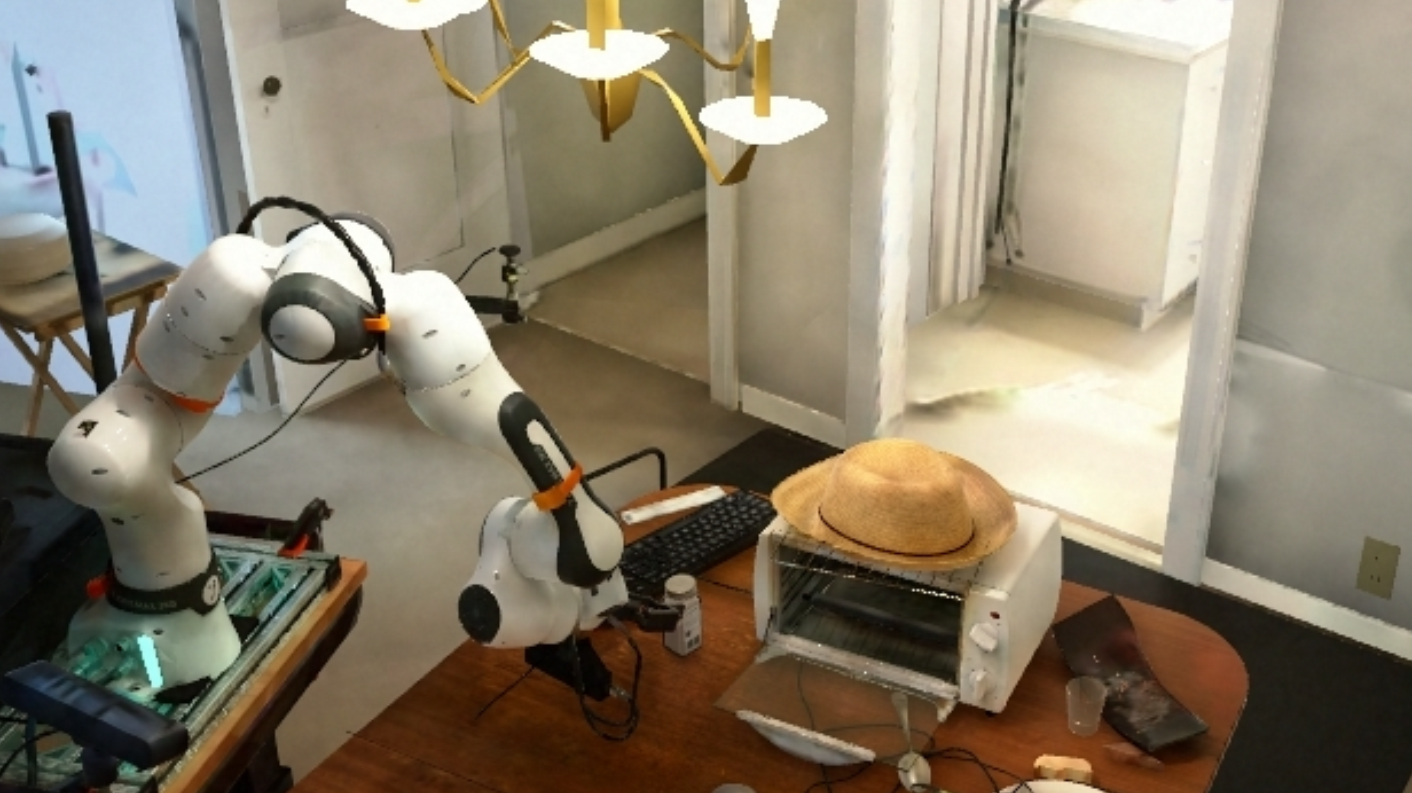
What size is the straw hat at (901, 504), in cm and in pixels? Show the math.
True span ~ 31.2 cm
Endpoints: (800, 471), (1007, 540)
Span in pixels = sqrt((1007 - 800)**2 + (540 - 471)**2) = 218 px
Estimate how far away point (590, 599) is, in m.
1.969
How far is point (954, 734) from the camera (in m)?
2.088
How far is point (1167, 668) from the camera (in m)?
2.222
